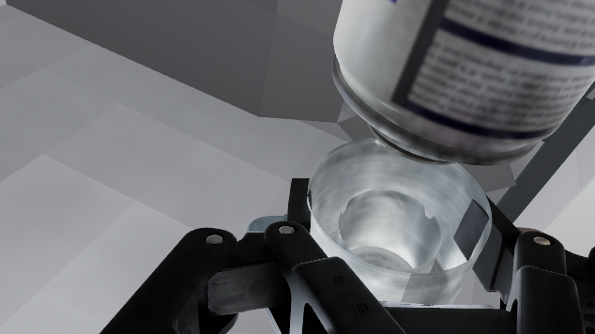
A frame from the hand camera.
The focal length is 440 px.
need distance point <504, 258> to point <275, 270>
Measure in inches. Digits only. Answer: 2.7
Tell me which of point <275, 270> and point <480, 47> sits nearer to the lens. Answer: point <480, 47>
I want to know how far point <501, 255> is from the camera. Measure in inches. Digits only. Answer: 5.1
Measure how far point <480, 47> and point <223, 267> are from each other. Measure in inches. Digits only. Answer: 3.0
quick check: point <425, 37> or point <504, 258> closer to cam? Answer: point <425, 37>
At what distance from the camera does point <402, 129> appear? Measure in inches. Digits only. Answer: 3.7
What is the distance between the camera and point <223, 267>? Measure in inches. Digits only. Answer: 4.3
